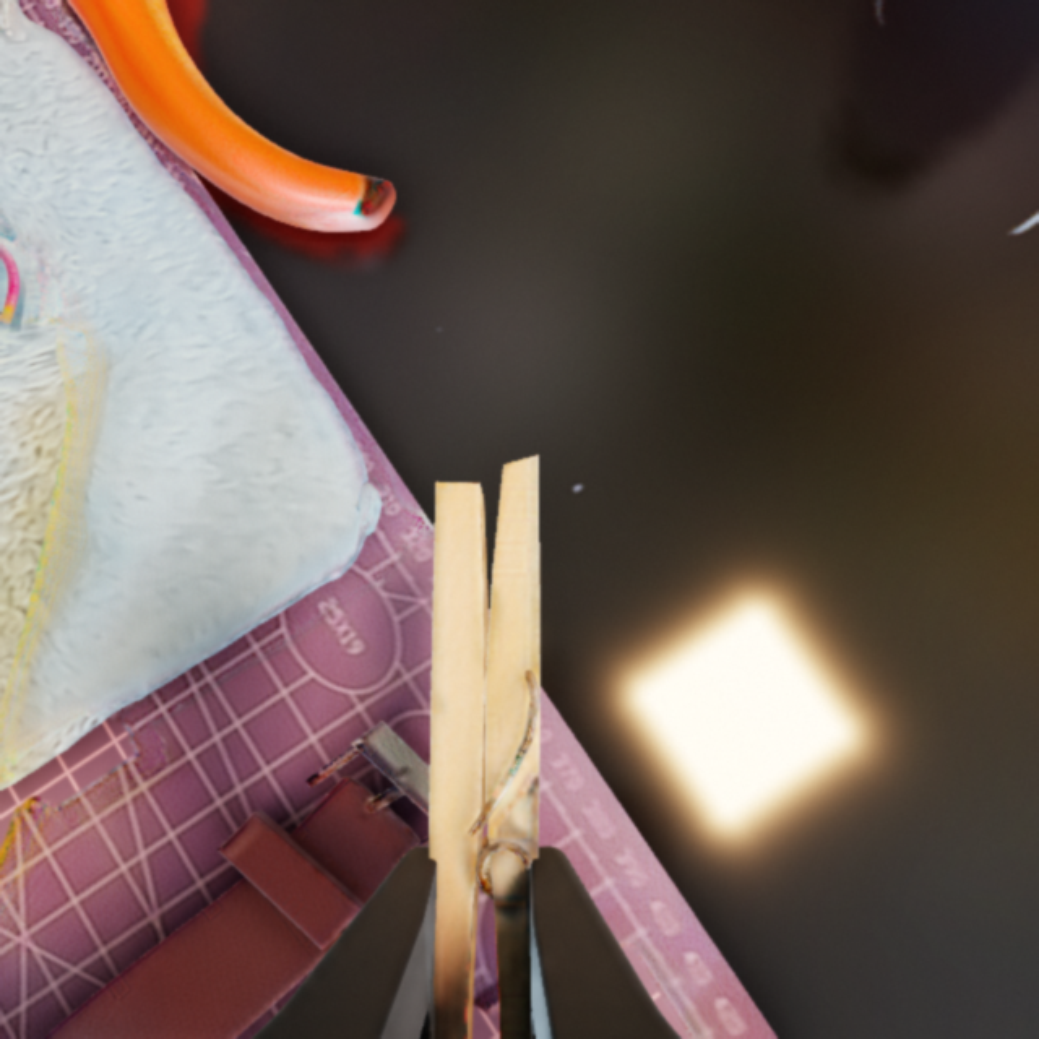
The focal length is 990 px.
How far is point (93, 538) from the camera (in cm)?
17.8
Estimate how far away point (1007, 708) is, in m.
0.182
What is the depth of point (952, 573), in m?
0.187
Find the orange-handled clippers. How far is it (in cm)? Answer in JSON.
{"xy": [216, 143], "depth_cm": 18.8}
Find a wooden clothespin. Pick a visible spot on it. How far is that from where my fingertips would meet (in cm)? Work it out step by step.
Where the fingertips would meet: pixel (486, 896), depth: about 10.0 cm
Wooden clothespin: pixel (471, 736), depth: about 9.5 cm
Forward = object depth - fingertip depth = 9.5 - 10.0 = -0.5 cm
Right of the fingertips: about -0.1 cm
Down from the fingertips: about -1.7 cm
Total distance = sqrt(forward^2 + right^2 + down^2) = sqrt((-0.5)^2 + (-0.1)^2 + (-1.7)^2) = 1.8 cm
